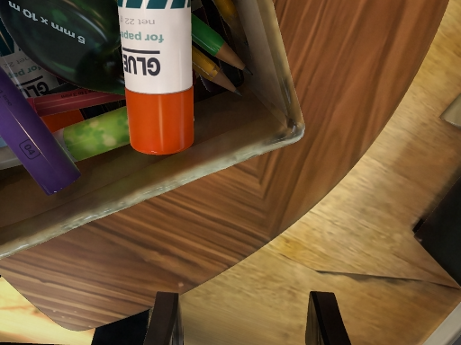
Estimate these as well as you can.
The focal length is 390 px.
L/R offset to the glue stick at x=152, y=23 from the tips?
=> Should be 3.2 centimetres left.
offset fingertips→the green pencil at x=211, y=44, gripper frame, all three axes
=> 1.3 centimetres left, 7.5 centimetres up and 7.4 centimetres forward.
Distance from the jaw tips to the glue stick at x=152, y=23 along the approach axis?
=> It's 4.8 centimetres.
